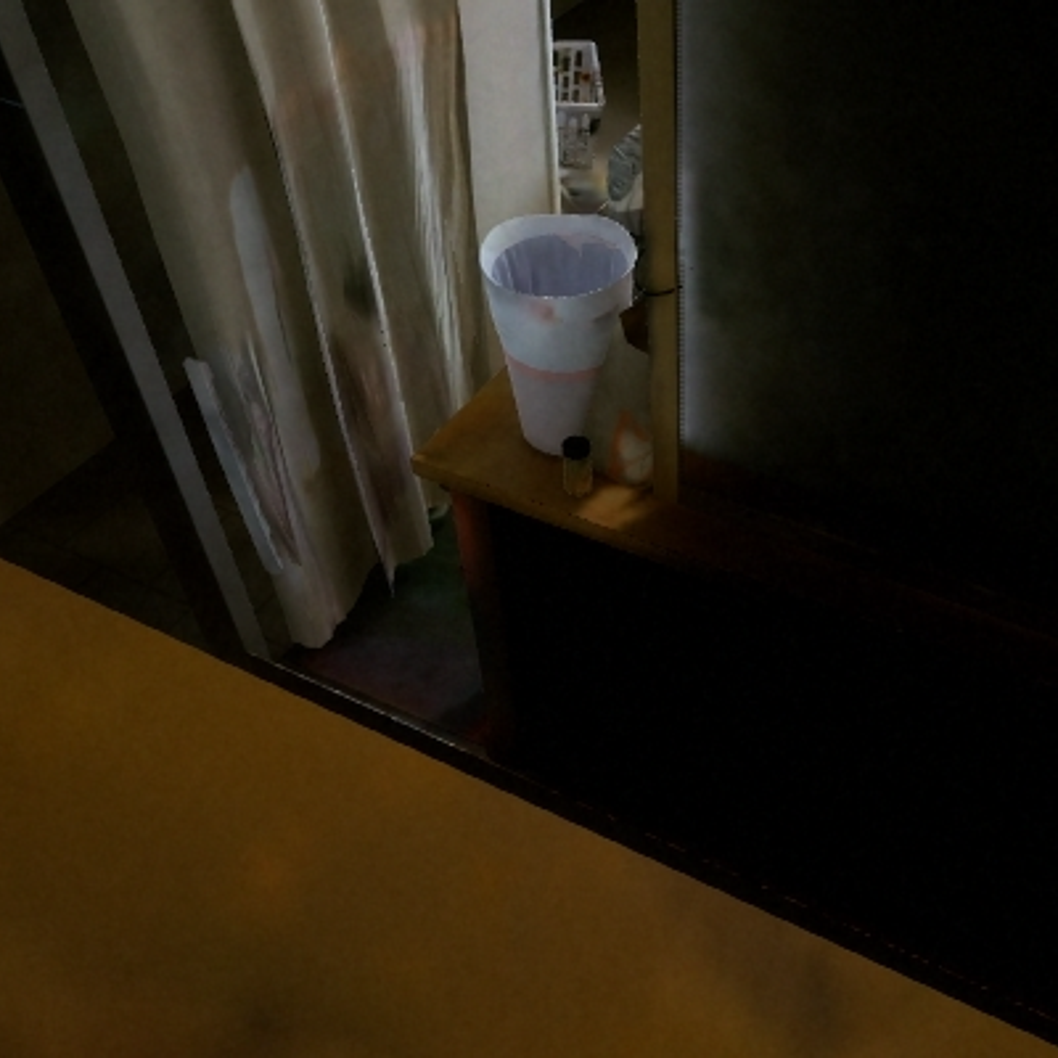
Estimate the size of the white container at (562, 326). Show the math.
Real size ≈ 27.2 cm
Opposite edges: (558, 214), (558, 380)
Size in pixels = 380 - 214 = 166 px
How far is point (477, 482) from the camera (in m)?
1.762
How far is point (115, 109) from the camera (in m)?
1.629
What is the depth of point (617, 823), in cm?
222.8
